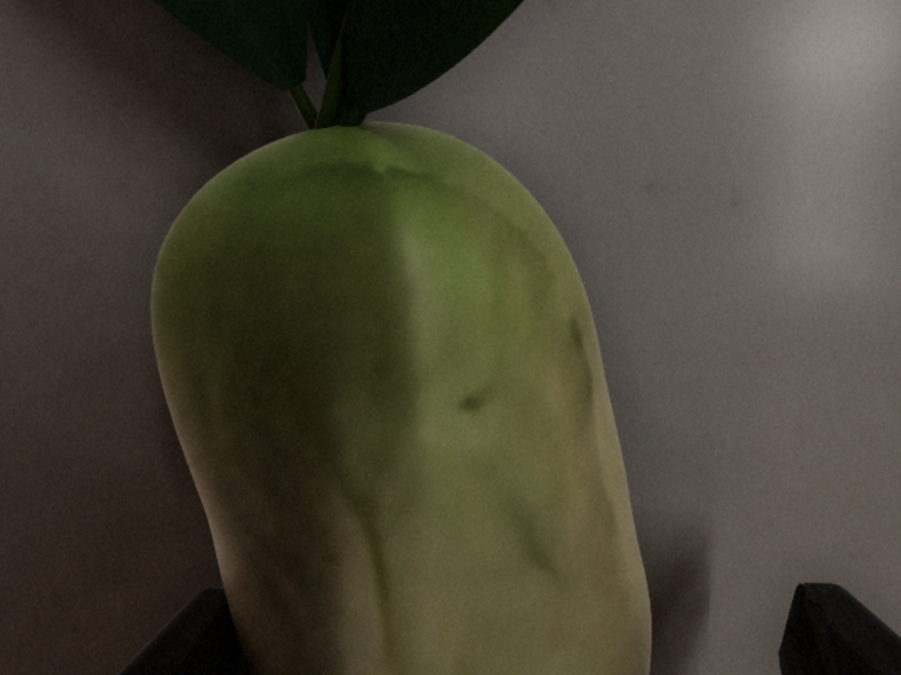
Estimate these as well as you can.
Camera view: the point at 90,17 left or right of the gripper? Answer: Left.
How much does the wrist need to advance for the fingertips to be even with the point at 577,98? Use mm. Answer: 36 millimetres.
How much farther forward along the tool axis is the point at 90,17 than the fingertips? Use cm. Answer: 3.8 centimetres.
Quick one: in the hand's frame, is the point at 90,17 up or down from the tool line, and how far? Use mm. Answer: Up: 70 millimetres.
